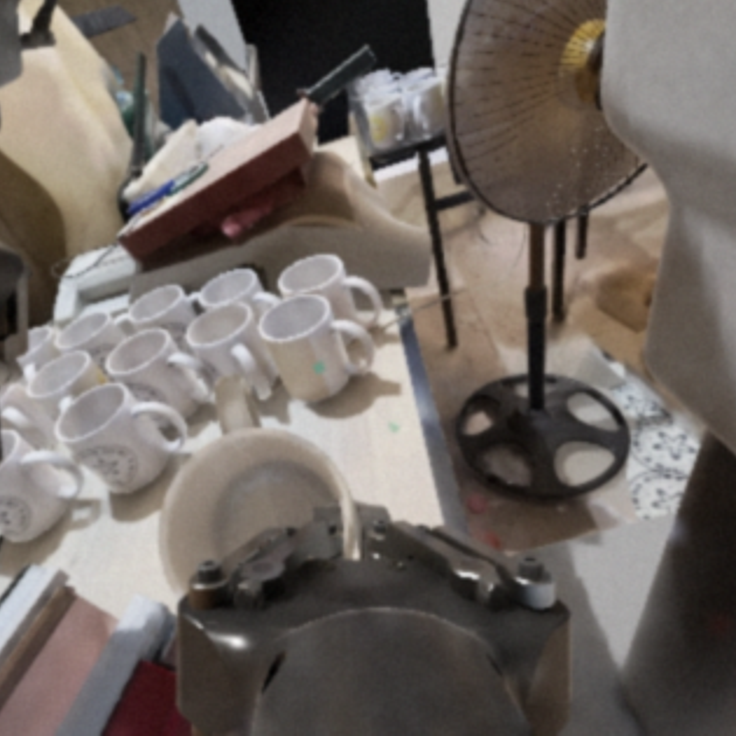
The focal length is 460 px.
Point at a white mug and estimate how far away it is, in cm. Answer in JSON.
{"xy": [311, 351], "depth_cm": 49.9}
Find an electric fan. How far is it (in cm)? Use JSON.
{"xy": [508, 52], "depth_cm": 53.0}
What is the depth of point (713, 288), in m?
0.239
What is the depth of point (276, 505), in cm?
28.4
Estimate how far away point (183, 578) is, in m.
0.199
